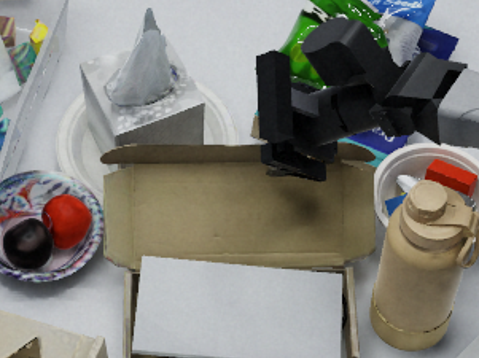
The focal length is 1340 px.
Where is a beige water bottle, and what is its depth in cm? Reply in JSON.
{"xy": [424, 277], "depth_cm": 141.0}
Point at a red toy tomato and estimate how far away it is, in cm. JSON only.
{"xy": [62, 220], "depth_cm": 155.5}
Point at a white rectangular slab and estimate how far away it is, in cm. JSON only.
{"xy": [183, 312], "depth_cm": 148.6}
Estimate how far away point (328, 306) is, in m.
1.517
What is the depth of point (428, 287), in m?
1.425
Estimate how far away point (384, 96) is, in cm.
136.3
